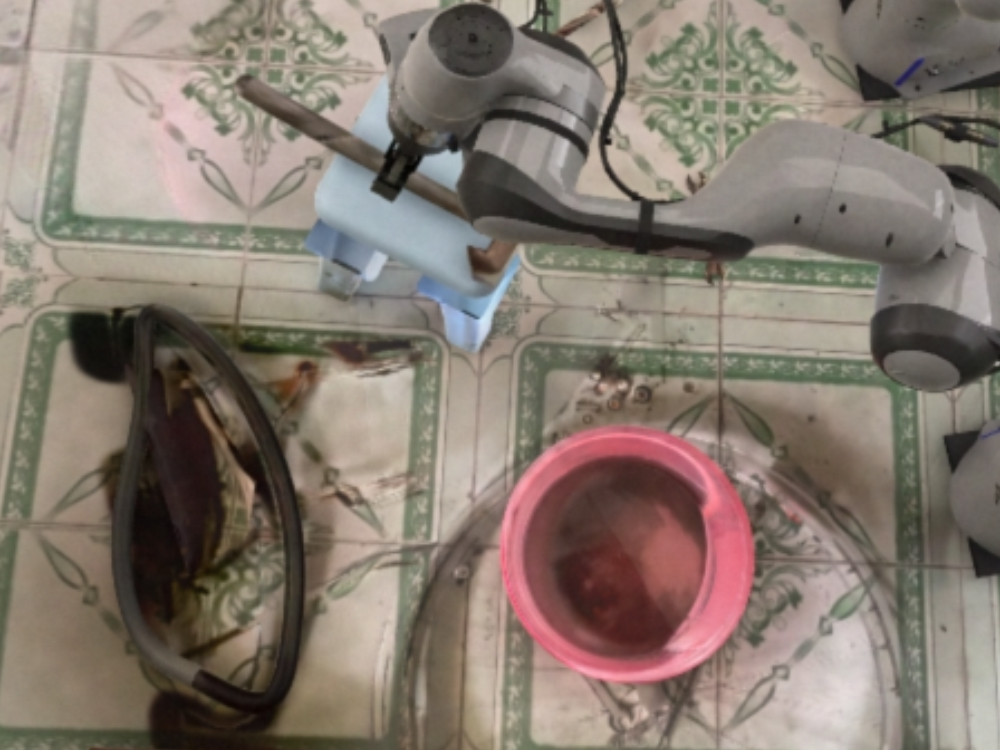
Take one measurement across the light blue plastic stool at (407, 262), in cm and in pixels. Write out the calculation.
Physical size ≈ 22.6 cm
Edges: (317, 215), (495, 309)
Size in the image = sqrt((495 - 317)^2 + (309 - 215)^2) = 201 px
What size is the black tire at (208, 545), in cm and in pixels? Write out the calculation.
Physical size ≈ 40.3 cm
Edges: (208, 332), (208, 698)
Size in the image = 698 - 332 = 366 px
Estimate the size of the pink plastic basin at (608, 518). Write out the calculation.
Physical size ≈ 27.8 cm
Edges: (627, 426), (627, 683)
Size in the image = 683 - 426 = 257 px
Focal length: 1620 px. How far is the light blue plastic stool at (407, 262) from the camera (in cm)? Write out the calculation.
Depth = focal length * physical size / size in the image = 1620 * 22.6 / 201 = 182.1 cm
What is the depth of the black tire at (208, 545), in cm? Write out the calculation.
Depth = focal length * physical size / size in the image = 1620 * 40.3 / 366 = 178.4 cm
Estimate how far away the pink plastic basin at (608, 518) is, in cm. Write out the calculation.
Depth = focal length * physical size / size in the image = 1620 * 27.8 / 257 = 175.2 cm
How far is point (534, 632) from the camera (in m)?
1.758
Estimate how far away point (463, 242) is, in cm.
179.7
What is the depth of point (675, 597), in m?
1.842
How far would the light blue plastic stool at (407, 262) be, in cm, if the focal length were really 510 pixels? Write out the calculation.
Depth = focal length * physical size / size in the image = 510 * 22.6 / 201 = 57.3 cm
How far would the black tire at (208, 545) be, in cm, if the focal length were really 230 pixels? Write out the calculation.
Depth = focal length * physical size / size in the image = 230 * 40.3 / 366 = 25.3 cm
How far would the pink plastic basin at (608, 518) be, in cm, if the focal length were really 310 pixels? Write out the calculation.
Depth = focal length * physical size / size in the image = 310 * 27.8 / 257 = 33.5 cm
